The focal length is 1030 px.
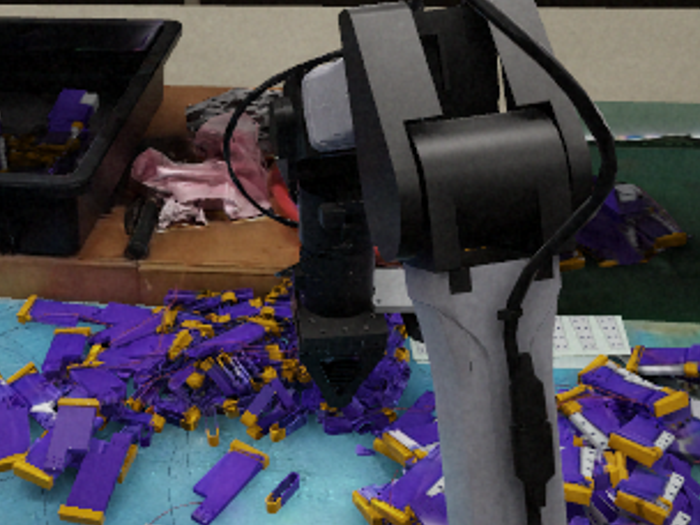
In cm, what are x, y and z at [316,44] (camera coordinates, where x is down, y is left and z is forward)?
(-34.0, 5.4, 160.9)

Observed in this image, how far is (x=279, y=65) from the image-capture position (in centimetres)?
154.2

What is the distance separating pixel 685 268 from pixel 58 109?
2.315 feet

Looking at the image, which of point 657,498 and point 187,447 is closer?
point 657,498

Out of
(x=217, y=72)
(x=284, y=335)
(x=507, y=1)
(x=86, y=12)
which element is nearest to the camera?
(x=507, y=1)

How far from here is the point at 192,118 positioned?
119.7 centimetres

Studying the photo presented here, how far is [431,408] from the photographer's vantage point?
90.0 centimetres

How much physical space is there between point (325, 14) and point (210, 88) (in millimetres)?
447

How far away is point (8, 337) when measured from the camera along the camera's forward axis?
976 mm

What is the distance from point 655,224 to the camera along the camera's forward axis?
114.5cm

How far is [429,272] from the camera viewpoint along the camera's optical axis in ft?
1.56

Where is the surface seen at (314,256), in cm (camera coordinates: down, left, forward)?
(-0.4, 2.7, 76.6)

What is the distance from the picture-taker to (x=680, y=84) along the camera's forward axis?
4.860 ft

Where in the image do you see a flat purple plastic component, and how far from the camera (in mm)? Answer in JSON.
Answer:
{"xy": [231, 475], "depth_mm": 825}

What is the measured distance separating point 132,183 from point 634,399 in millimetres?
542

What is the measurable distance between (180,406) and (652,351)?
0.42 m

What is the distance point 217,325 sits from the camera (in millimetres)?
967

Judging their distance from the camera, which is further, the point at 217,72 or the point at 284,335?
the point at 217,72
